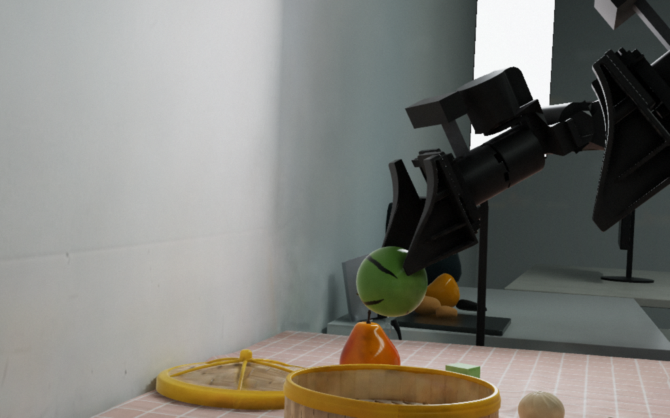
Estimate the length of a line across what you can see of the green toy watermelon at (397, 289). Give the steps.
Physical span ≈ 7.4 cm
Edges: (366, 256), (415, 308)
Apparent span = √((415 - 366)² + (308 - 256)²) = 71 px
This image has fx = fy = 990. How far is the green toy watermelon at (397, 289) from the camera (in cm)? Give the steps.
Depth = focal length · physical span / apparent span = 990 · 7.4 / 71 = 103.2 cm
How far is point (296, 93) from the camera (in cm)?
184.1
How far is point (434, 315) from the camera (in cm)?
226.9
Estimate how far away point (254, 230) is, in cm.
163.6
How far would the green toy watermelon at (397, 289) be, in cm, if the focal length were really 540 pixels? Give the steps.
Depth = focal length · physical span / apparent span = 540 · 7.4 / 71 = 56.3 cm
